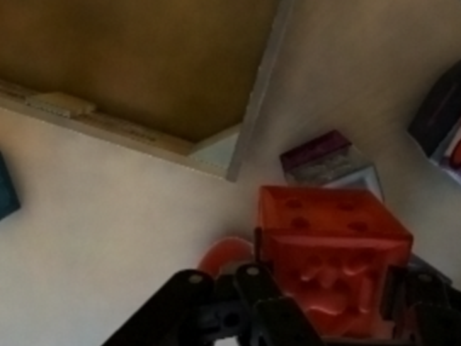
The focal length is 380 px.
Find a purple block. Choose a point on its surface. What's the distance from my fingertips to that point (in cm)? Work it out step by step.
Where the fingertips would meet: pixel (316, 249), depth ≈ 17.1 cm
Purple block: pixel (327, 142), depth ≈ 31.3 cm
Ahead = object depth - fingertip depth = 31.3 - 17.1 = 14.2 cm
Right of the fingertips ≈ 3.4 cm
Down from the fingertips ≈ -8.2 cm
Distance = sqrt(ahead^2 + right^2 + down^2) = sqrt(14.2^2 + 3.4^2 + (-8.2)^2) = 16.7 cm
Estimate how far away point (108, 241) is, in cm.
36.3
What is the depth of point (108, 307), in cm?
39.4
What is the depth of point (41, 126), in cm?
32.1
